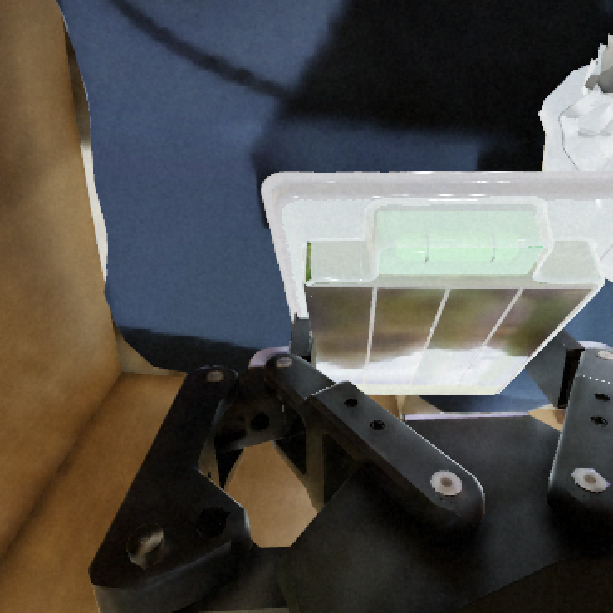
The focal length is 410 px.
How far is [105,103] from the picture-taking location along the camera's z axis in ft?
0.59

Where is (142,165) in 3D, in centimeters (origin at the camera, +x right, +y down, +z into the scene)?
(-7.5, -6.8, 19.3)

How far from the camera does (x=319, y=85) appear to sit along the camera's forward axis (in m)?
0.16

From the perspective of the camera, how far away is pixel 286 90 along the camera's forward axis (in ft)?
0.53

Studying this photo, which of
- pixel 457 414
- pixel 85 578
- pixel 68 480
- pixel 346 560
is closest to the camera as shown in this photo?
pixel 346 560

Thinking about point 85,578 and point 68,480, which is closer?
point 85,578

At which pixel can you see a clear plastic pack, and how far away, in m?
(422, 283), 0.104 m

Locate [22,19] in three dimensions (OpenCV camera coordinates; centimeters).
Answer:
(-11.2, -11.7, 16.4)

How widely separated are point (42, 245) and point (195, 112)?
0.10m

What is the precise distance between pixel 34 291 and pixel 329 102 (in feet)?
0.52

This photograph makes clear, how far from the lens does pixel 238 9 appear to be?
14.8 centimetres

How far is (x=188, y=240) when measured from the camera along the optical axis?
0.21 m

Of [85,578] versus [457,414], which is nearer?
[457,414]

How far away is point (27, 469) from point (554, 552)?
22.6 centimetres

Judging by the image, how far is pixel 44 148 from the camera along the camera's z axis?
191 mm

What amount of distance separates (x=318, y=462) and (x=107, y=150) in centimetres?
16.9

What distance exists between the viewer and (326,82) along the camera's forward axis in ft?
0.52

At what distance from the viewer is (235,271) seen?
0.731 ft
